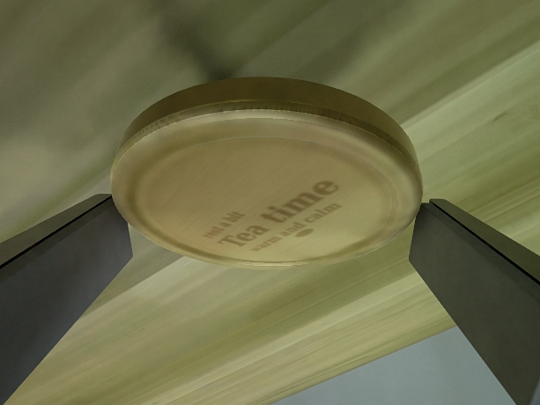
Measured from the camera, is the spot at pixel column 416, row 77 farther than the wooden coaster located at column 267, row 168?
Yes
The spot at pixel column 223, row 165 or the spot at pixel column 92, row 167, farther from camera?
spot at pixel column 92, row 167
How far is the wooden coaster located at column 267, row 168 from the spot at pixel column 304, row 69 in inches? No need to be exact. Leave out the unit.
4
Is the spot at pixel column 356, row 328 nearer to the camera than the spot at pixel column 26, row 97, or the other way round?
spot at pixel column 26, row 97
Need to know if the spot at pixel column 363, row 232 is further from the camera than the spot at pixel column 304, row 69.
No
